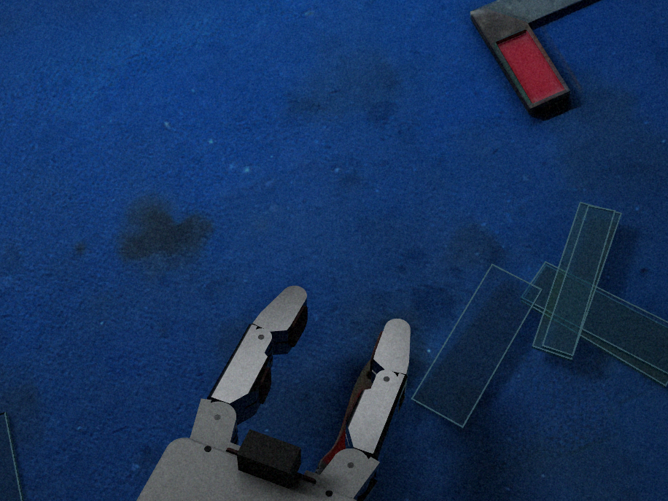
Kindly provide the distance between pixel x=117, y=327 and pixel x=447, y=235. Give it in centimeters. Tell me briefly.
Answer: 31.1 centimeters or so.
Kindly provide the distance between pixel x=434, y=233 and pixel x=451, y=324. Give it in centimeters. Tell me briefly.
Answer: 8.9 centimeters or so.
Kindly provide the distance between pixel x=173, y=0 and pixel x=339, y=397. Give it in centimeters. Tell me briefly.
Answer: 46.2 centimeters or so.
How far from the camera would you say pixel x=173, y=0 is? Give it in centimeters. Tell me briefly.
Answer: It's 111.1 centimeters away.
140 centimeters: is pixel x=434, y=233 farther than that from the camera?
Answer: no
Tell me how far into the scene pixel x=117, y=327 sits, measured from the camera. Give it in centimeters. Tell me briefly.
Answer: 96.9 centimeters or so.
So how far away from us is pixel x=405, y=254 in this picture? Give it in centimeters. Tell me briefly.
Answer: 97.3 centimeters.
